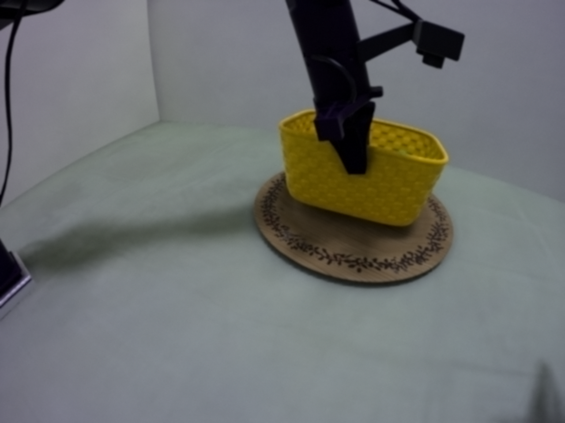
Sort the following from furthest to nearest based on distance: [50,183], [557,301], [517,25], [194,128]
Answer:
[194,128], [50,183], [517,25], [557,301]

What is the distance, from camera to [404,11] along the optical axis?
0.487ft

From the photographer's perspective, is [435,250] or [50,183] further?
[50,183]

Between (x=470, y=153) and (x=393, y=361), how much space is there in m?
0.544

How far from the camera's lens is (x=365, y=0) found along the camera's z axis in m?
0.443

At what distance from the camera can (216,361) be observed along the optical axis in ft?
0.695

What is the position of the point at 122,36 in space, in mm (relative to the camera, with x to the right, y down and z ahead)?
(-509, -558, 620)

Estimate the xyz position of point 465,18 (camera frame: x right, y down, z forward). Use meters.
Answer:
(0.386, -0.408, 0.367)

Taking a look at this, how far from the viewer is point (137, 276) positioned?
29.2cm

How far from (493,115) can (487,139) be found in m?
0.061

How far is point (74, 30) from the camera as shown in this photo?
0.465 meters

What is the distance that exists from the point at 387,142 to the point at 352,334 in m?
0.317

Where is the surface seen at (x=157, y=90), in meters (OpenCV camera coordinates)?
(-0.450, -0.436, 0.825)

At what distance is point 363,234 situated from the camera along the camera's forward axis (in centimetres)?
35.1

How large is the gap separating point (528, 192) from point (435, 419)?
61.5cm

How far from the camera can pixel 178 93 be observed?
794mm

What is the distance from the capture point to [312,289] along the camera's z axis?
0.283 meters

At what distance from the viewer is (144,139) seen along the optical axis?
71.7 cm

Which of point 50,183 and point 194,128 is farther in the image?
point 194,128

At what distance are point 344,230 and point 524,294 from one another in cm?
27.9

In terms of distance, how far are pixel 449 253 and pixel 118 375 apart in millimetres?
419

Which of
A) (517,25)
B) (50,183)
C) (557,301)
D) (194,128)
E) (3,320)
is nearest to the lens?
(3,320)

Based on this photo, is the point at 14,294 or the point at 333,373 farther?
the point at 14,294
